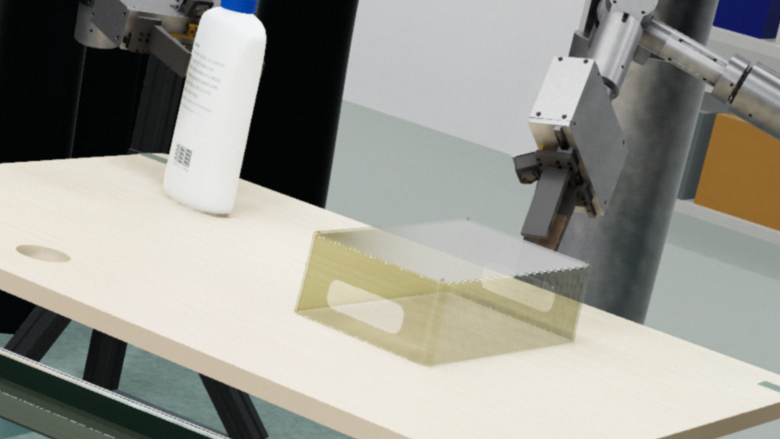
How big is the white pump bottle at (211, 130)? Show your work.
Real size ≈ 20.4 cm
Edge pixels: (195, 208), (236, 12)
Size in pixels = √((236 - 195)² + (208 - 12)²) = 200 px
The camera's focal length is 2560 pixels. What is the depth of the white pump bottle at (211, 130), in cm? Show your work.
Distance from the camera = focal length × real size / size in pixels = 2560 × 20.4 / 200 = 261.1 cm
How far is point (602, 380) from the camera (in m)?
2.302
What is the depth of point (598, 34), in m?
2.576
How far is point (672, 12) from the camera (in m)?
2.790
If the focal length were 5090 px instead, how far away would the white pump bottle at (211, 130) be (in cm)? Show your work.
Distance from the camera = focal length × real size / size in pixels = 5090 × 20.4 / 200 = 519.2 cm
